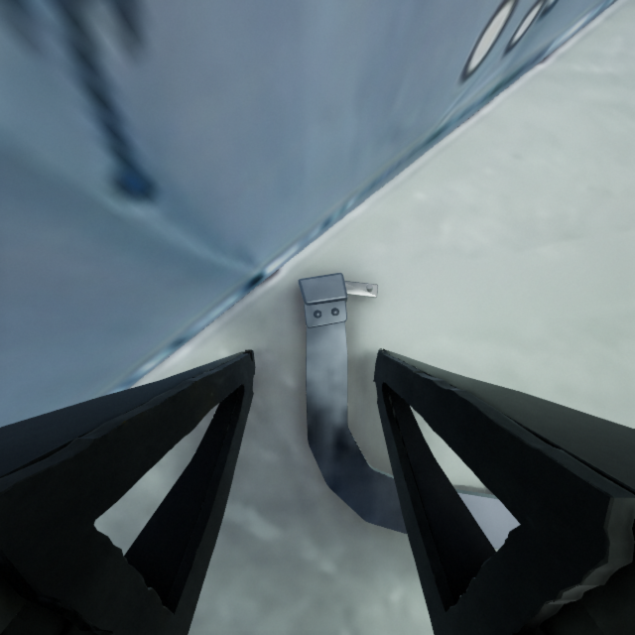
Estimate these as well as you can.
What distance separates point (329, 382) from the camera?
~9.0 cm
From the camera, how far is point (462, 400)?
~3.4 cm
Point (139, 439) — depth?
~3.1 cm
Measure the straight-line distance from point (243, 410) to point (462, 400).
~6.6 cm
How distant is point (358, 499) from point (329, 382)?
~4.6 cm
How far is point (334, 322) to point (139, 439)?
~7.4 cm
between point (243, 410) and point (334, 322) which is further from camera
Point (334, 322)
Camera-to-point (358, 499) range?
~8.1 cm
